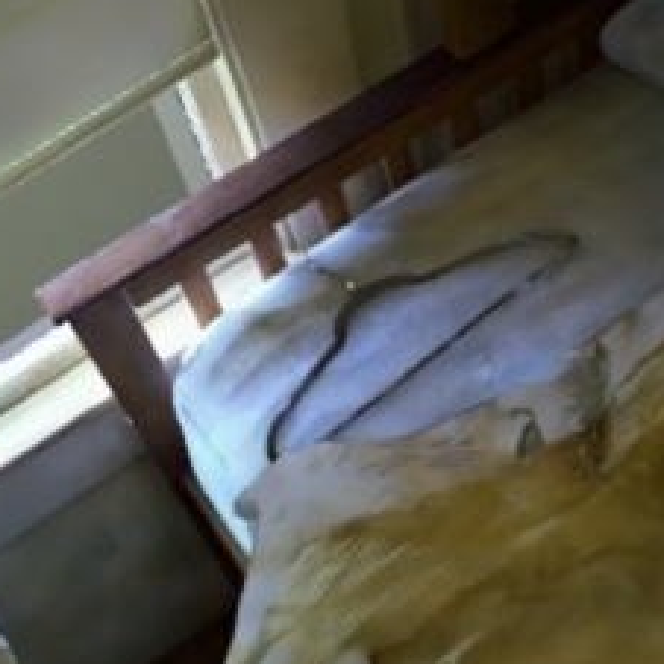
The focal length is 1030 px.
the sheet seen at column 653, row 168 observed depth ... 1.3 meters
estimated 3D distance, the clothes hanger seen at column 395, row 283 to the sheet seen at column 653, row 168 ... 0.3 meters
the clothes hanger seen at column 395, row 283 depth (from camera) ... 1.2 meters
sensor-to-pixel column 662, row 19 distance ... 1.3 meters
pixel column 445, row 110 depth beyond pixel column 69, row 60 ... 0.2 meters
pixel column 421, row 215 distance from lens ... 1.3 meters
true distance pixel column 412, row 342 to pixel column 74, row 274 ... 0.4 meters
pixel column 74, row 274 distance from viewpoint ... 1.2 meters
